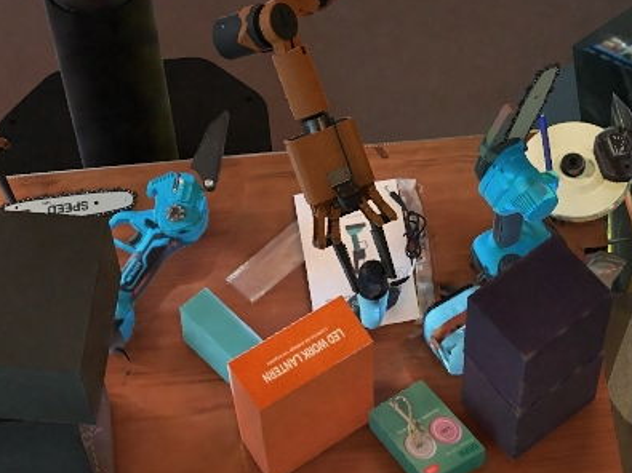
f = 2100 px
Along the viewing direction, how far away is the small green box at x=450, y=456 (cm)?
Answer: 257 centimetres
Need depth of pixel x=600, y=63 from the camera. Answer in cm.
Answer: 347 centimetres
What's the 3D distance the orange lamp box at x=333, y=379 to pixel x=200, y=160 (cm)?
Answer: 40 centimetres
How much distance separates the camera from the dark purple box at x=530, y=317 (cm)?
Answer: 241 centimetres
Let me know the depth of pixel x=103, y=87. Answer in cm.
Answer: 314 centimetres
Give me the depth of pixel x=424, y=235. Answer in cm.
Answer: 278 centimetres
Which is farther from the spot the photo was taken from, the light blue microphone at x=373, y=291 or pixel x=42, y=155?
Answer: pixel x=42, y=155
